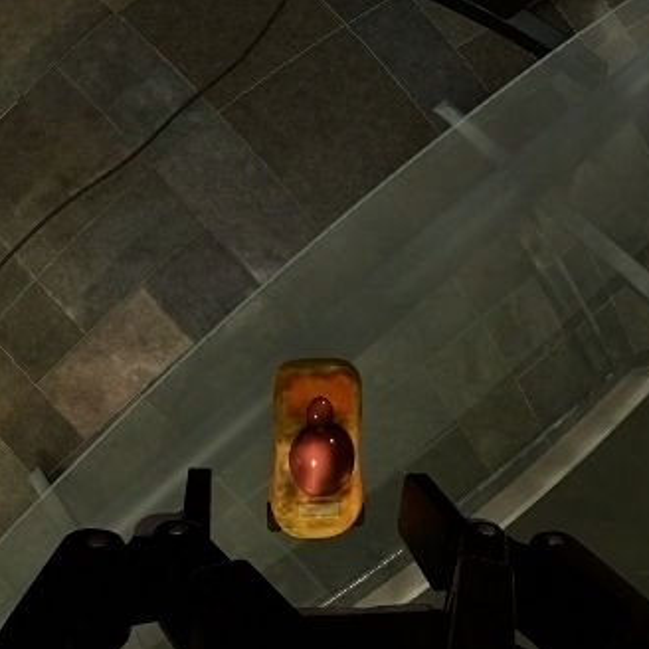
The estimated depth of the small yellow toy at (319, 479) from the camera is 18.9 centimeters.
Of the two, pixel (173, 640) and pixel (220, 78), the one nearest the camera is pixel (173, 640).
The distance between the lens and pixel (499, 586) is 9.0 centimeters.
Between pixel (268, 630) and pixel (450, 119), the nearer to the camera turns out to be pixel (268, 630).
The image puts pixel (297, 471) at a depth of 19.1 centimeters.
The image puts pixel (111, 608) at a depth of 9.6 centimeters.
